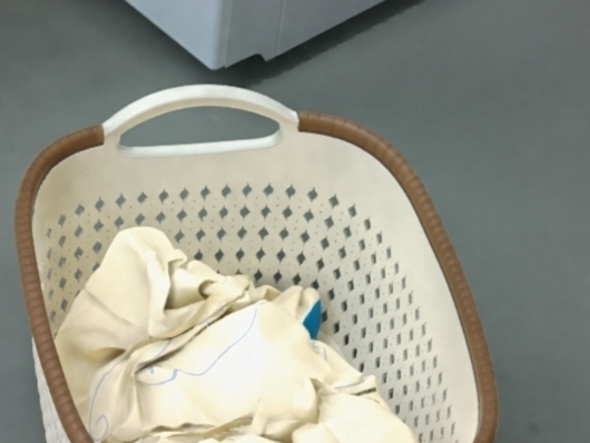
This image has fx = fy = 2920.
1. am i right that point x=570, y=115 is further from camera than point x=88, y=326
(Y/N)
Y.
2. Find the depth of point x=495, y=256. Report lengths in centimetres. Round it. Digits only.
184
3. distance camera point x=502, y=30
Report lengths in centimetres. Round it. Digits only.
200
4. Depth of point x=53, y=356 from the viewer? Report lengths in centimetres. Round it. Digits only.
151
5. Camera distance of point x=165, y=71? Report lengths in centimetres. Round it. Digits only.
193
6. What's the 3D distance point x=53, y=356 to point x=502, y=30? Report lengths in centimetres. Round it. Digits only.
59
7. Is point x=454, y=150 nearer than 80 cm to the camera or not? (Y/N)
N.
